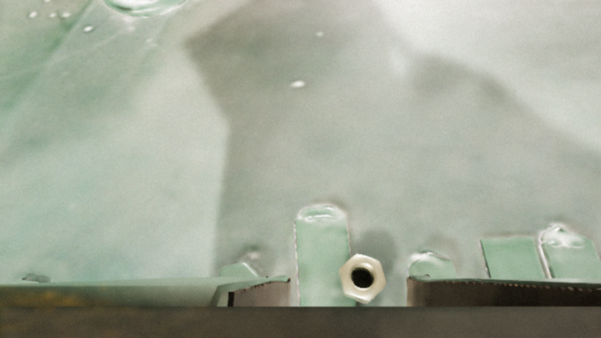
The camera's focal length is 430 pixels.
Query: What is the Euclidean distance from the gripper fingertips to the metal hex nut? Use cm. No need to be exact.
Result: Roughly 6 cm.
Query: Do I correct left or right to get aligned with pixel x=406, y=198?
Result: Right.
Query: what's the in-plane offset to pixel x=5, y=183 from the tool tip's line
Use cm. No need to be exact.
Result: 13 cm to the left, 2 cm up.
Query: gripper-frame offset to pixel x=377, y=197? Use cm. No need to be exact.
Result: 2 cm to the right, 1 cm up, 8 cm forward.
Query: State the up/down offset of pixel x=406, y=198 from the gripper's pointing line in the gripper's own frame. Use cm. No need to be exact.
Result: 1 cm up.
Query: How far forward along the approach axis does pixel x=406, y=198 sit relative to the gripper's fingertips? Use cm. No need to be exact.
Result: Roughly 8 cm.
